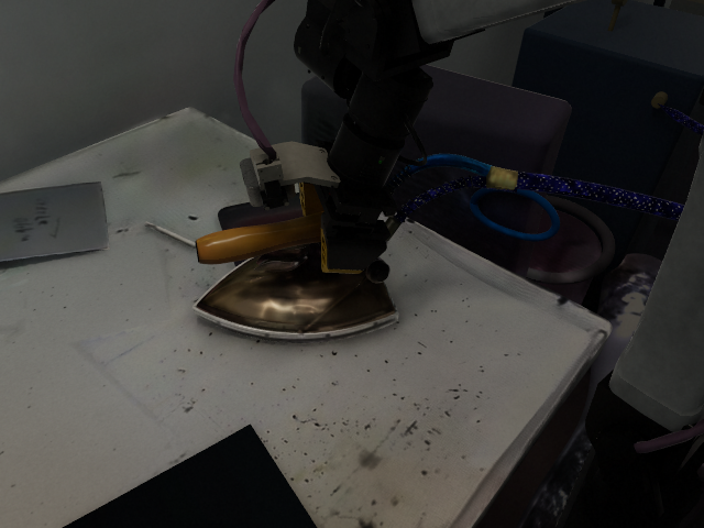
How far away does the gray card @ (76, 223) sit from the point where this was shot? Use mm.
705 mm.
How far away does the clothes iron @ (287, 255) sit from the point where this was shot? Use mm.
592 mm.
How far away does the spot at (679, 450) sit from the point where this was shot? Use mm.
342 mm.
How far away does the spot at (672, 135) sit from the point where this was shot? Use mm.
1187 mm.
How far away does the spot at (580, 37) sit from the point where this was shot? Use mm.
1243 mm.
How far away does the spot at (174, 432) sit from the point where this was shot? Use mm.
499 mm.
